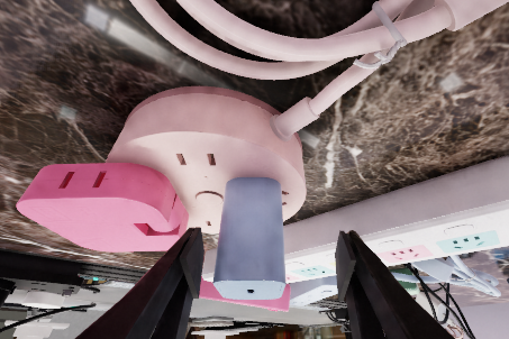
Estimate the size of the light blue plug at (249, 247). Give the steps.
True size ≈ 5.4 cm
Opposite edges: (249, 177), (249, 299)
Size in the image = 299 − 177 = 122 px
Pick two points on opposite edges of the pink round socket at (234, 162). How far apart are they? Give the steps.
True size ≈ 7.9 cm
Opposite edges: (112, 148), (303, 170)
Size in the image = √((303 − 112)² + (170 − 148)²) = 192 px
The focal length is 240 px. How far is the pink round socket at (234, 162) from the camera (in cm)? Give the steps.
Depth = focal length × true size / size in the image = 240 × 7.9 / 192 = 9.9 cm
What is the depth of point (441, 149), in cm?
13.9
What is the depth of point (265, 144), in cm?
9.5
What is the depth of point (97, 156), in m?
0.146
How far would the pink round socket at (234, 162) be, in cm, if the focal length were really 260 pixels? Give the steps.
Depth = focal length × true size / size in the image = 260 × 7.9 / 192 = 10.7 cm
